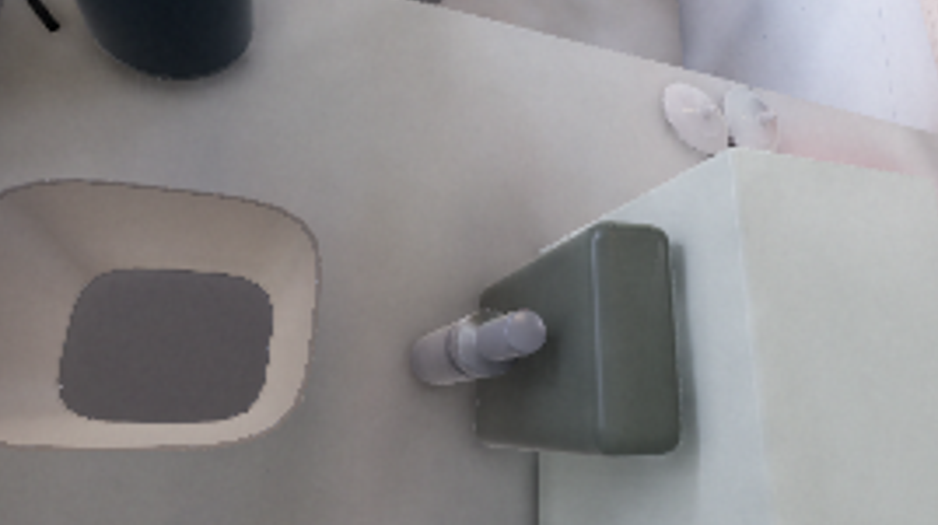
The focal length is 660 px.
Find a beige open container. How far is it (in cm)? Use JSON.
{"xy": [162, 271], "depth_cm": 58.3}
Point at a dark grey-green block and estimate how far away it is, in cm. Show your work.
Pixel: (596, 299)
Endpoints: (579, 231), (579, 455)
Size in the image = 455 − 231 = 224 px
Physical size ≈ 14.9 cm
Distance from the camera = focal length × physical size ÷ size in the image = 660 × 14.9 ÷ 224 = 43.9 cm
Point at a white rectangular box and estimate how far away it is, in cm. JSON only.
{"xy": [827, 400], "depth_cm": 40.5}
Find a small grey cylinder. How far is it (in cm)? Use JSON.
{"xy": [488, 334], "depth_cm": 49.4}
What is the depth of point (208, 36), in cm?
58.1
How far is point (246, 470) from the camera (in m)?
0.565
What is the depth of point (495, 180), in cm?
74.2
